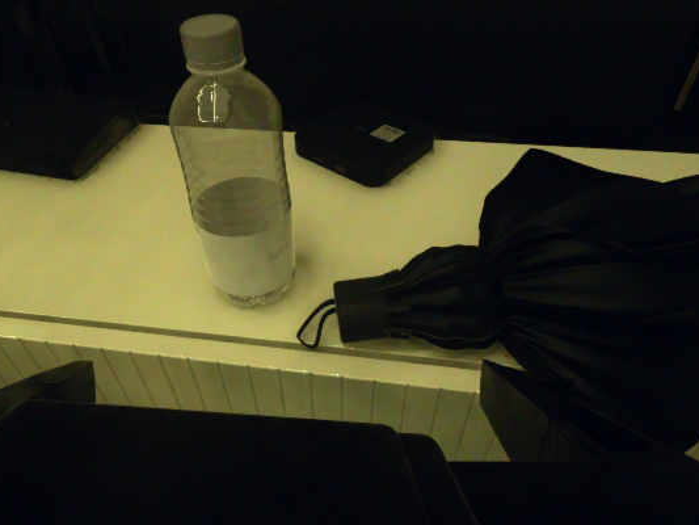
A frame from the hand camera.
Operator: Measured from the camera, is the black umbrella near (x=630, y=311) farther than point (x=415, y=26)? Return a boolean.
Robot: false
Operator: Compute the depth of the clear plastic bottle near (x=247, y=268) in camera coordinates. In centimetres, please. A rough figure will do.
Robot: 34 centimetres
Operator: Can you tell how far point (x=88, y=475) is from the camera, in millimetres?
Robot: 24 millimetres
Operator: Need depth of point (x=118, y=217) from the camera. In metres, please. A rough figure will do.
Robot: 0.46 metres
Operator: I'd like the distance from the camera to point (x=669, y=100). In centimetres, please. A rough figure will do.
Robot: 54 centimetres
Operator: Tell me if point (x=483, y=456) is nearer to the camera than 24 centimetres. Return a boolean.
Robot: false
